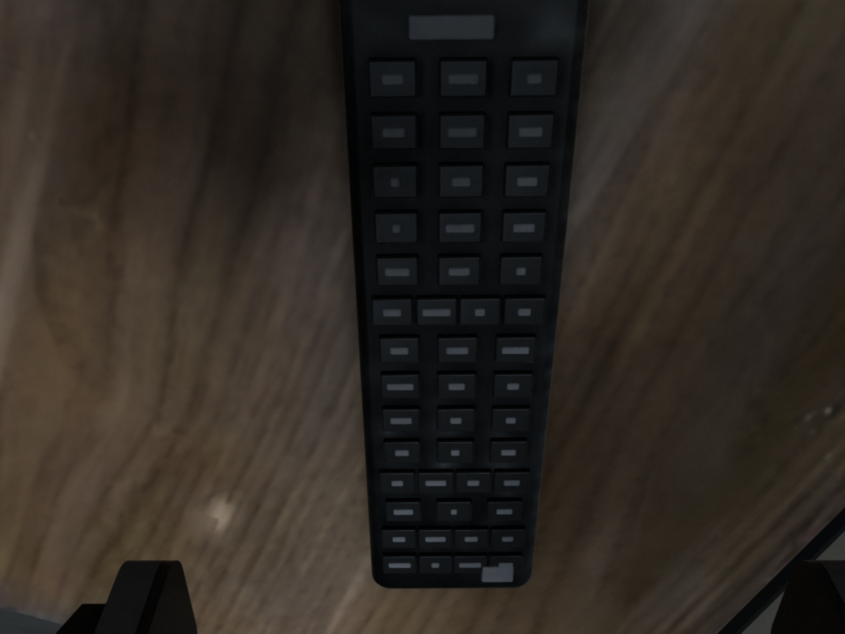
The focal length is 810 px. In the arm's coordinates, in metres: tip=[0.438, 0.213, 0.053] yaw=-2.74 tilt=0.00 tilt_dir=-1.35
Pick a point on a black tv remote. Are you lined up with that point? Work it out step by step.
Black tv remote: at (439, 284)
Spot straight below the gripper: (466, 357)
Offset right in the picture ≈ -0.006 m
Offset up in the picture ≈ 0.018 m
Picture right, in the arm's axes = (cos(yaw), sin(yaw)) = (cos(-2.74), sin(-2.74)) = (-0.920, -0.391)
Picture up, in the arm's axes = (-sin(yaw), cos(yaw)) = (0.391, -0.920)
Move = offset right * picture right + offset up * picture up = -0.006 * (-0.920, -0.391) + 0.018 * (0.391, -0.920) = (0.013, -0.014) m
Goal = tip + move = (0.438, 0.213) + (0.013, -0.014) = (0.451, 0.199) m
Length of the move = sqrt(0.013^2 + (-0.014)^2) = 0.019 m
Lined up (within 0.02 m)? 0.019 < 0.02, so yes
